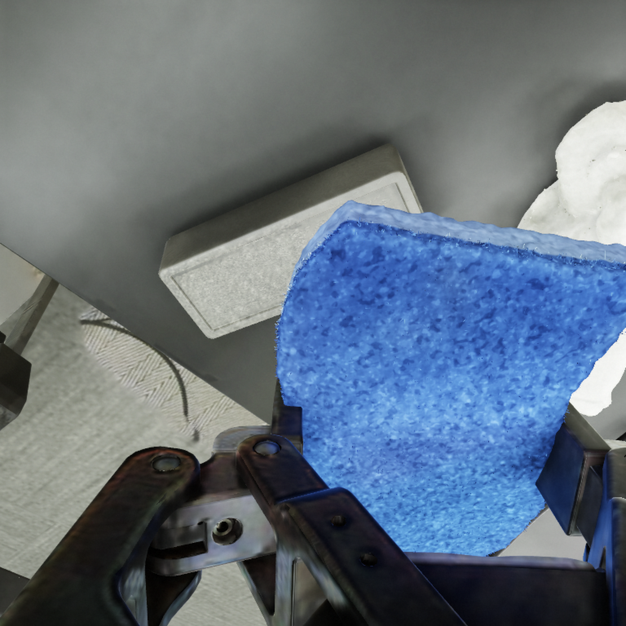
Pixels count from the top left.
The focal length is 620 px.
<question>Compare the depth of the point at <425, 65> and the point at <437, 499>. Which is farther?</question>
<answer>The point at <425, 65></answer>
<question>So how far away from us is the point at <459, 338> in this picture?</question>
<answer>12.9 cm</answer>
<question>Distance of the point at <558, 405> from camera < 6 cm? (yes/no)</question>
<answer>No</answer>
